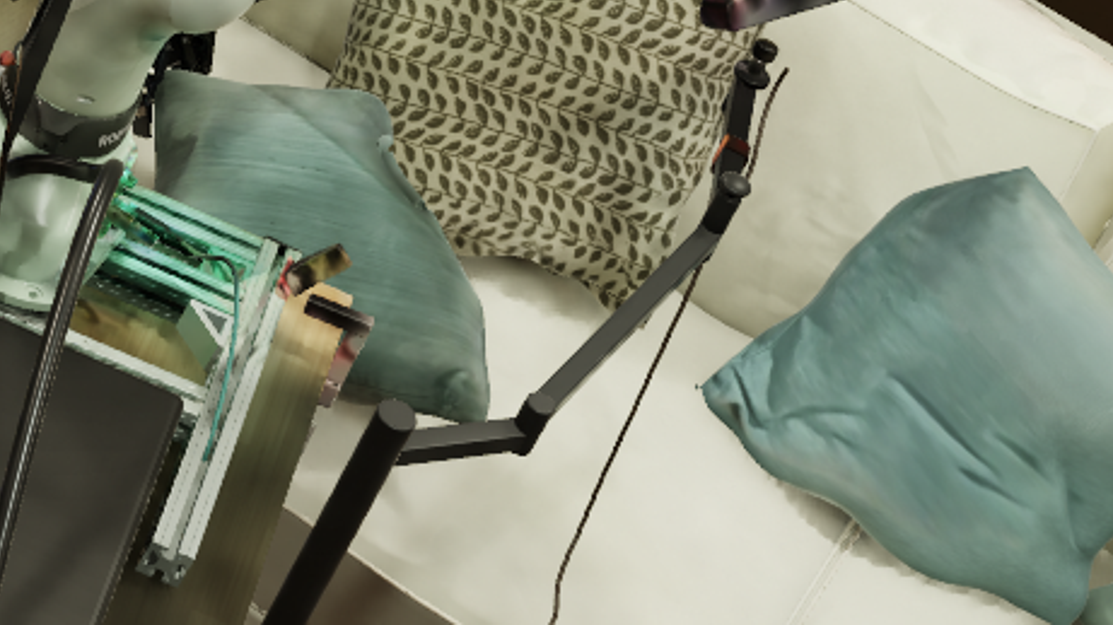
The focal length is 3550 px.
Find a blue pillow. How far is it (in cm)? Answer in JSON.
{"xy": [959, 387], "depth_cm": 357.0}
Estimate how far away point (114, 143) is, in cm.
305.0
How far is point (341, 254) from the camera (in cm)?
315.4
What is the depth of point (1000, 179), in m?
3.62
